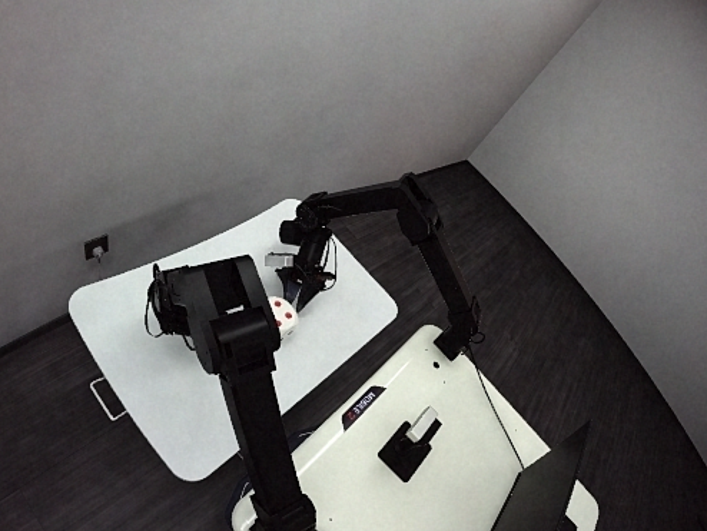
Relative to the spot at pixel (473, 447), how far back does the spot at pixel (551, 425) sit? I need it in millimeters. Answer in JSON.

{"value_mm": 1221}

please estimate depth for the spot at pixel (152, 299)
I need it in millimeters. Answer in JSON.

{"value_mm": 652}

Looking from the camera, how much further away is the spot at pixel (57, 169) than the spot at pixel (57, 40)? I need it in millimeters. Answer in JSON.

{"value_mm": 237}

